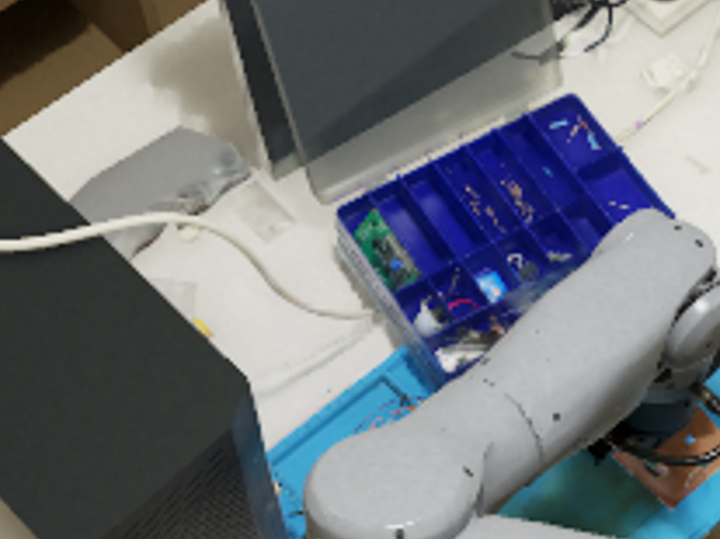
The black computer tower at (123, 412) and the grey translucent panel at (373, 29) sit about 0.52 m from each other.
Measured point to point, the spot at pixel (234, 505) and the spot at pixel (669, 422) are 0.35 m apart.
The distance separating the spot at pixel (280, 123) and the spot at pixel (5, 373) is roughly 0.53 m.
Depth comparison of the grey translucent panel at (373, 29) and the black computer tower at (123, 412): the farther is the grey translucent panel.
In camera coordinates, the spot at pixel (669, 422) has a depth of 1.45 m.
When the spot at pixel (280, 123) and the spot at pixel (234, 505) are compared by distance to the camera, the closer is the spot at pixel (234, 505).
